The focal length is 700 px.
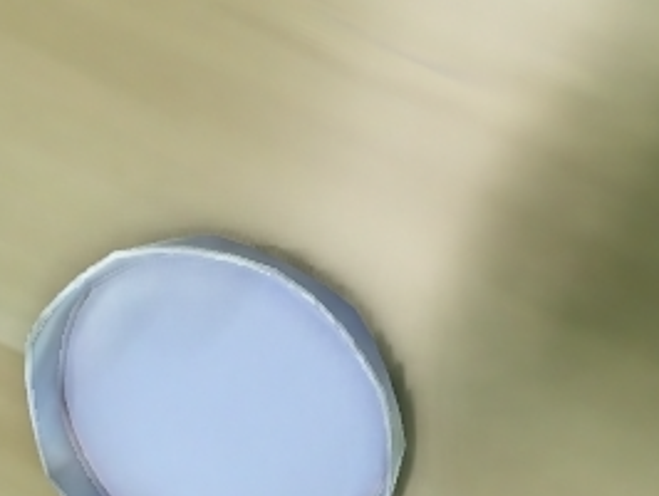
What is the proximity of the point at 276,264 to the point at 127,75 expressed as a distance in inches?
2.48

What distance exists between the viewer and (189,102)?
197mm

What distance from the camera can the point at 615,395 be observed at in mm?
178

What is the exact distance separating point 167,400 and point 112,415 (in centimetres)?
2.0

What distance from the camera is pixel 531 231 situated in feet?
0.573

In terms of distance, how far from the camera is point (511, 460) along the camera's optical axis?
193 millimetres

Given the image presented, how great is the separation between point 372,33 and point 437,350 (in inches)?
3.35

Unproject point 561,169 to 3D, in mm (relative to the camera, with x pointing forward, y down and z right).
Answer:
(168, -19, 59)

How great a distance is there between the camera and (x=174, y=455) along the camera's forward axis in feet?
0.745

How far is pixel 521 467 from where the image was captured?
19.2 centimetres

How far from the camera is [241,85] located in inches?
7.52

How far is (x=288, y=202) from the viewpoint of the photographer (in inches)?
7.68

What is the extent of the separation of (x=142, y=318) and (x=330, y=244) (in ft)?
0.205

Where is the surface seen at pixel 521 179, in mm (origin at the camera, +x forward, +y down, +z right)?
(172, -17, 50)

